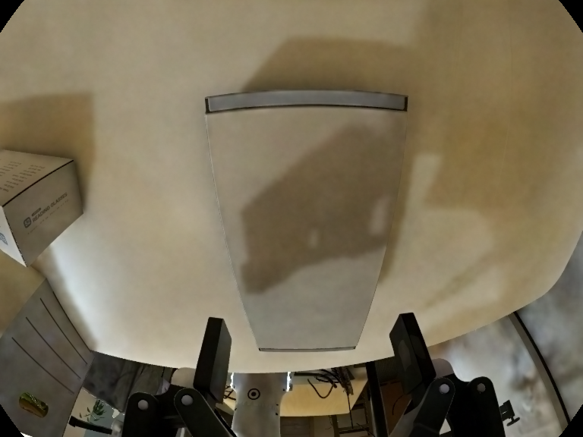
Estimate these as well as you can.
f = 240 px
How far is the small box seen at column 299, row 196 in front of your fingers, counting only the direction they point? In centimetres, please. Roughly is fine.
1 cm along the approach axis.

How much does the wrist need to advance for the fingertips to be even with the spot at column 117, row 285? In centimetres, please. Roughly is fine.
Something like 6 cm.

The spot at column 204, row 11 — how far ahead of the fingertips along the approach axis? In centimetres, please. Roughly is fine.
About 6 cm along the axis.

